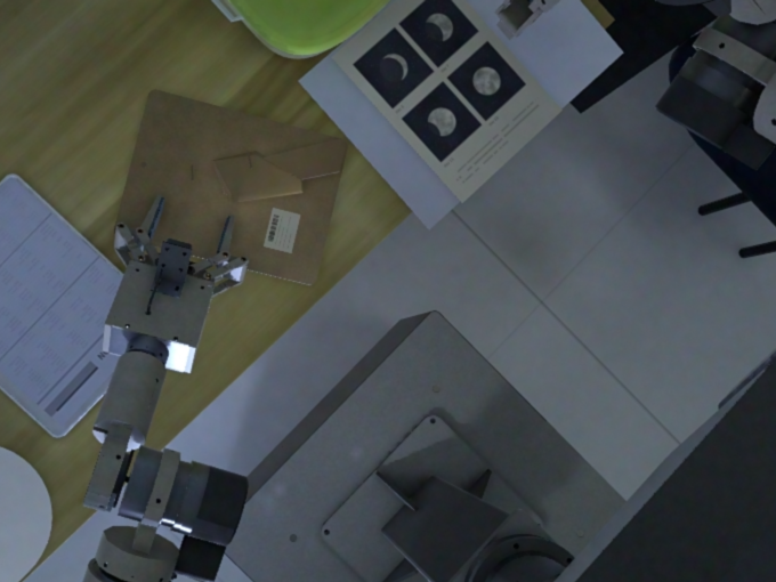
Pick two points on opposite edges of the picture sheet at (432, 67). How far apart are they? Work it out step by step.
True size ≈ 20.8 cm
Edges: (382, 11), (512, 156)
Size in pixels = sqrt((512 - 382)^2 + (156 - 11)^2) = 195 px
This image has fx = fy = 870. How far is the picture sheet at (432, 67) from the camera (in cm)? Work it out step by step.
Depth = focal length * true size / size in pixels = 870 * 20.8 / 195 = 92.8 cm
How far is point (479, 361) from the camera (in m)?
1.374
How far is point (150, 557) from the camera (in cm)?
67.1
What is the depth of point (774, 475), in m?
0.418
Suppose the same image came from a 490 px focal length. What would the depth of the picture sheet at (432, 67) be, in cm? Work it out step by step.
Depth = focal length * true size / size in pixels = 490 * 20.8 / 195 = 52.3 cm
